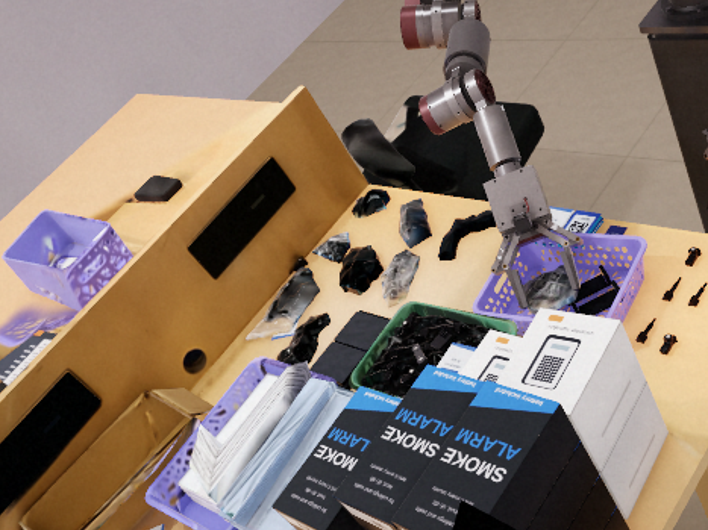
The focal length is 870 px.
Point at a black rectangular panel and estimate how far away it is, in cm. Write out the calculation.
Location: (214, 236)
Edge pixels: (201, 262), (283, 173)
Span in the image = sqrt((283 - 201)^2 + (262 - 173)^2) = 121 px
Actual span ≈ 23.6 cm
Distance = focal length * actual span / span in the image = 870 * 23.6 / 121 = 169.7 cm
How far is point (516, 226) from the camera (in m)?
1.284
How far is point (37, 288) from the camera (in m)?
1.630
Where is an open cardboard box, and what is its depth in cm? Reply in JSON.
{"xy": [67, 520], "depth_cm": 146.4}
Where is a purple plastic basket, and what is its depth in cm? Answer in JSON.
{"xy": [632, 244], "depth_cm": 130.6}
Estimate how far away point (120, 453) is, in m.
1.498
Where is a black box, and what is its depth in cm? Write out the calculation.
Location: (522, 453)
Edge pixels: (442, 445), (538, 510)
Span in the image = sqrt((538 - 442)^2 + (510 - 445)^2) = 116 px
Actual span ≈ 11.7 cm
Distance = focal length * actual span / span in the image = 870 * 11.7 / 116 = 87.8 cm
